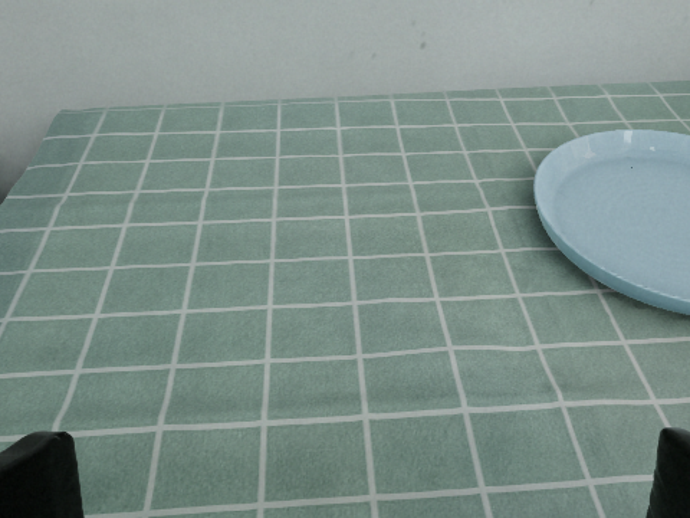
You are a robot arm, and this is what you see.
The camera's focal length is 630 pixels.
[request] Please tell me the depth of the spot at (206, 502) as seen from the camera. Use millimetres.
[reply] 267
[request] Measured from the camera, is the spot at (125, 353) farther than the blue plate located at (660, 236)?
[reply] no
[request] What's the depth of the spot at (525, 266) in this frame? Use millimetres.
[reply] 374
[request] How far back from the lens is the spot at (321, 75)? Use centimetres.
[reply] 53.1
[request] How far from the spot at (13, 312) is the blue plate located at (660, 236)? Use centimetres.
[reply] 38.1
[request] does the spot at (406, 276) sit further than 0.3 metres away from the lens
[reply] yes
